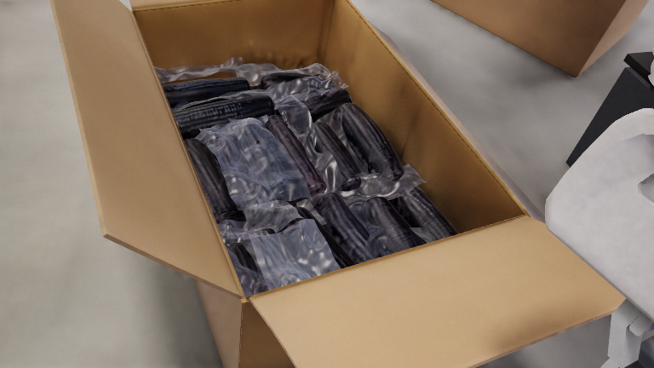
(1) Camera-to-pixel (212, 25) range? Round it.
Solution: approx. 0.75 m
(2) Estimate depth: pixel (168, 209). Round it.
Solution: approx. 0.42 m
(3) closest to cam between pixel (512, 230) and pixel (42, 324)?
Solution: pixel (512, 230)
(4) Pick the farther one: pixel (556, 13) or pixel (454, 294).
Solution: pixel (556, 13)
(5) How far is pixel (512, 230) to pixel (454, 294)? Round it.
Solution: approx. 0.12 m
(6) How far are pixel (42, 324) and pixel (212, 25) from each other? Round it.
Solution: approx. 0.42 m
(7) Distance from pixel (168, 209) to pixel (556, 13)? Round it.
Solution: approx. 0.92 m
